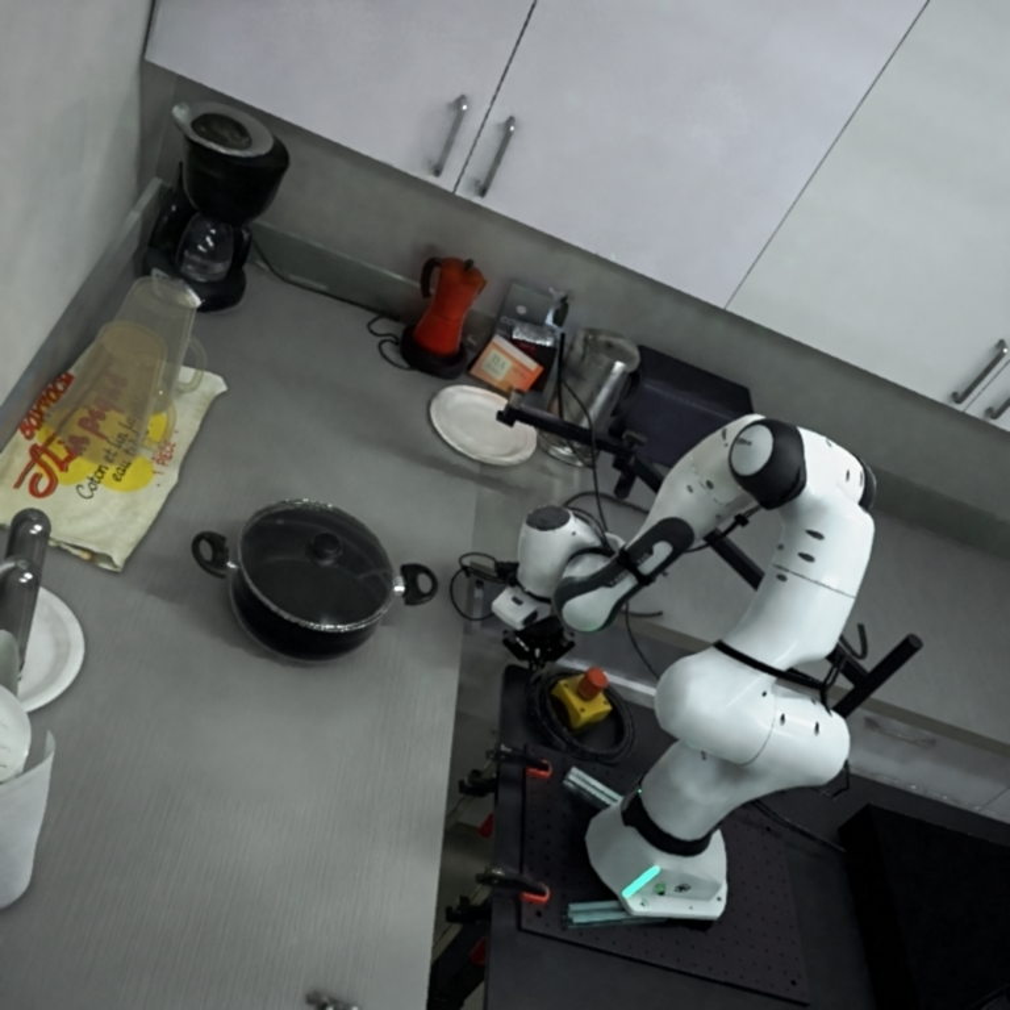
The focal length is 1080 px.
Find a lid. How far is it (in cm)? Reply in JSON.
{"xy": [333, 553], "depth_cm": 158.3}
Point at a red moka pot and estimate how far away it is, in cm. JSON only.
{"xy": [450, 282], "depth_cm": 213.7}
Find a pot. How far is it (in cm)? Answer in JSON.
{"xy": [262, 616], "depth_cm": 154.9}
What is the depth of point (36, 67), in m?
1.200
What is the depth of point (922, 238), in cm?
181.2
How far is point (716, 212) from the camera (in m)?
1.800
